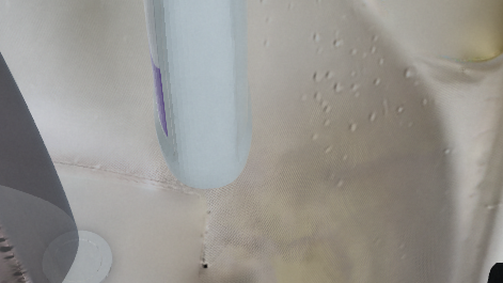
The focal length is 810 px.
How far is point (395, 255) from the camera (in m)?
0.42
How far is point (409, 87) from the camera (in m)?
0.43
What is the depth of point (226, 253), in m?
0.58
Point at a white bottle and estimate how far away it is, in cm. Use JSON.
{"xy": [199, 101], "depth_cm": 29.5}
